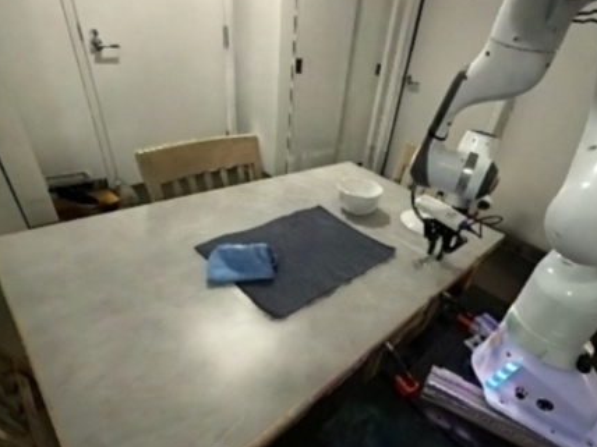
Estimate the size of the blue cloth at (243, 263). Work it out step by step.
Real size ≈ 15.4 cm
Edge pixels: (206, 263), (276, 263)
Size in the image = 276 - 206 = 70 px
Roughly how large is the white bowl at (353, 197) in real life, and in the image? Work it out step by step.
Real size ≈ 13.7 cm
Edge pixels: (337, 196), (380, 196)
Size in the image = 380 - 337 = 43 px
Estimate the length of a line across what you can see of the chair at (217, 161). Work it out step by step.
Real size ≈ 41.9 cm
Edge pixels: (141, 176), (259, 153)
Size in the image = √((259 - 141)² + (176 - 153)²) = 120 px
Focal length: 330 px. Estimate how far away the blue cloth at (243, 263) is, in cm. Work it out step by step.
Distance = focal length · real size / size in the image = 330 · 15.4 / 70 = 72.6 cm
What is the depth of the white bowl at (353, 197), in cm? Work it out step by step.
Distance = focal length · real size / size in the image = 330 · 13.7 / 43 = 105.1 cm
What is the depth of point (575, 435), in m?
0.502
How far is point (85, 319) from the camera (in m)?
0.595
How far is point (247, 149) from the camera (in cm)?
120.6
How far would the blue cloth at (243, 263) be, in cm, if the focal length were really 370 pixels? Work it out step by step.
Distance = focal length · real size / size in the image = 370 · 15.4 / 70 = 81.4 cm
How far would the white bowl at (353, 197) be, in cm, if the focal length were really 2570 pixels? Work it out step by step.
Distance = focal length · real size / size in the image = 2570 · 13.7 / 43 = 818.8 cm
